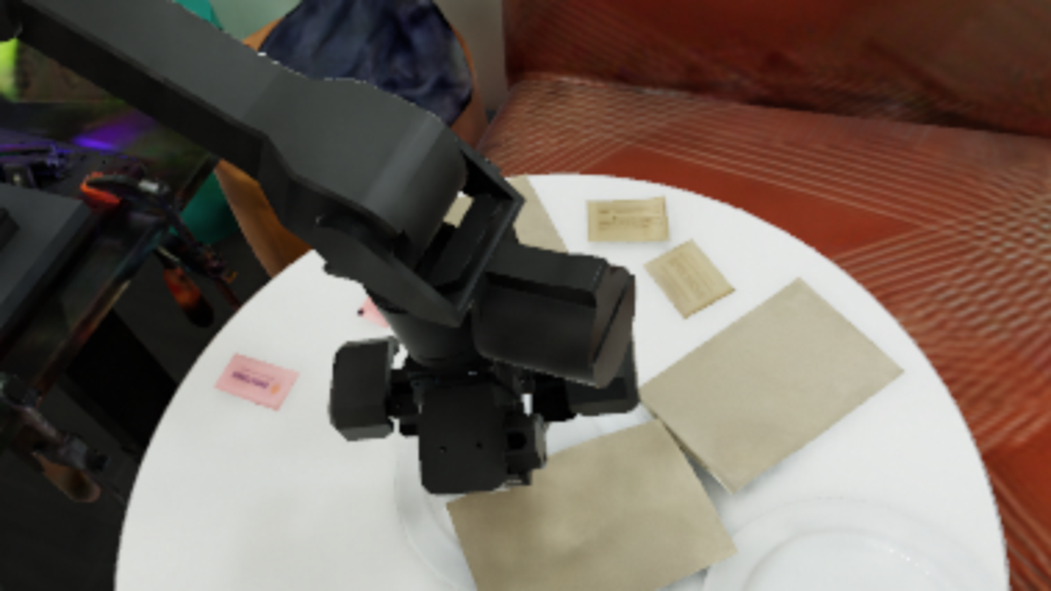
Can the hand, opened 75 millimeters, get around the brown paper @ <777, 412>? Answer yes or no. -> no
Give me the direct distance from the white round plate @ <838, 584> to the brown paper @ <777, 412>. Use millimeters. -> It's about 126 millimeters.
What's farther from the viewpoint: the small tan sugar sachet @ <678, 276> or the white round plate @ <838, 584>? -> The small tan sugar sachet is further.
